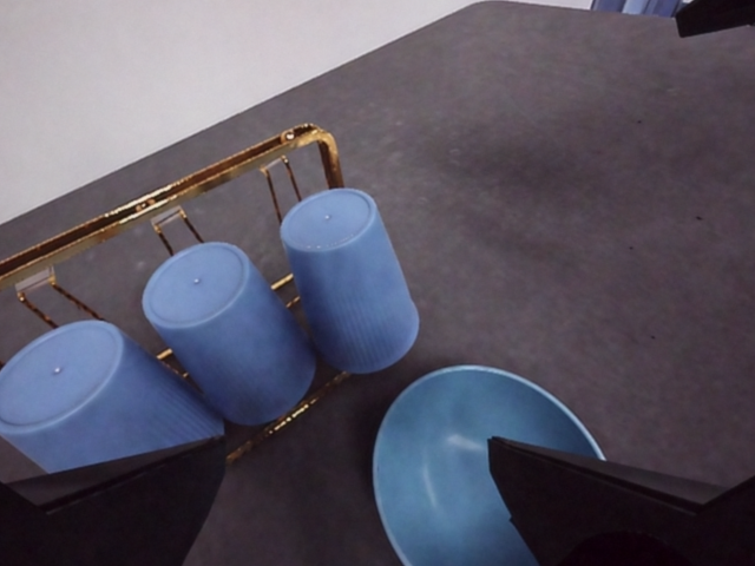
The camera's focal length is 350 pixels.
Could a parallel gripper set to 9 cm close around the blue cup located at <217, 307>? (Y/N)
Y
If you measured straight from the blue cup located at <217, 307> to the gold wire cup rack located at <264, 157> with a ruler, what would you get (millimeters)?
90 mm or so.
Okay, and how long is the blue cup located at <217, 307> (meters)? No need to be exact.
It's about 0.13 m long.
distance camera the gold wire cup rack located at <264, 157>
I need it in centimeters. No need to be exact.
I'd estimate 20 cm.
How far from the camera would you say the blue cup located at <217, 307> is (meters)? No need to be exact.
0.17 m.
